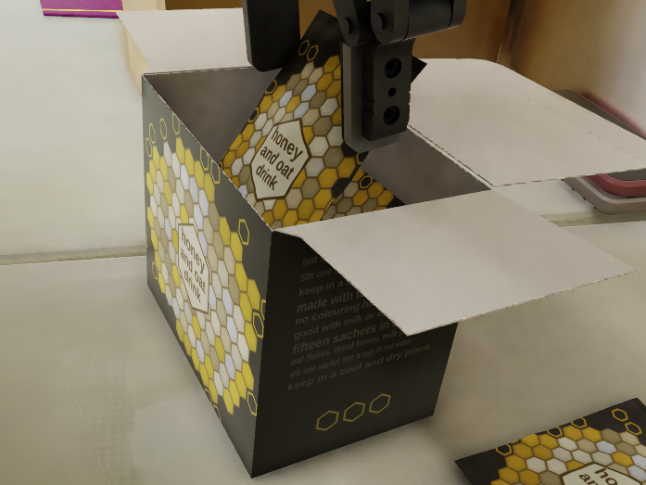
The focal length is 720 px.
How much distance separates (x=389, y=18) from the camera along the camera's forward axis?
0.195 metres

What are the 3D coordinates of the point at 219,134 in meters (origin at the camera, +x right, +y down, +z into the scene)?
(-0.049, -0.051, 0.342)

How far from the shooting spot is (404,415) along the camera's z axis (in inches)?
11.85

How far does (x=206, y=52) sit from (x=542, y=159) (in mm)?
160

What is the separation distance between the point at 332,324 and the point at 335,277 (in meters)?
0.020

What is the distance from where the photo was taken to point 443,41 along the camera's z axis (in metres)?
0.679

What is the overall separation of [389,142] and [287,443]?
11.9cm

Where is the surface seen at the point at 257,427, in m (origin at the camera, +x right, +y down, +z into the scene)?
(-0.024, 0.066, 0.258)

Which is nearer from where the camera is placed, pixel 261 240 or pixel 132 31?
pixel 261 240

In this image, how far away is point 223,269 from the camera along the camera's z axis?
0.846 feet

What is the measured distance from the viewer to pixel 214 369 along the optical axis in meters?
0.290

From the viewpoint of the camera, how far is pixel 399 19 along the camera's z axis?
0.194 metres

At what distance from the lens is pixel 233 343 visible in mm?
263

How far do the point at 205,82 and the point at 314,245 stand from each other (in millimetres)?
148

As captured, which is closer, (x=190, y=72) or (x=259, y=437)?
(x=259, y=437)

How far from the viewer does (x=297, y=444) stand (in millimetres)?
276

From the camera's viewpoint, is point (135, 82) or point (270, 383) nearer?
point (270, 383)
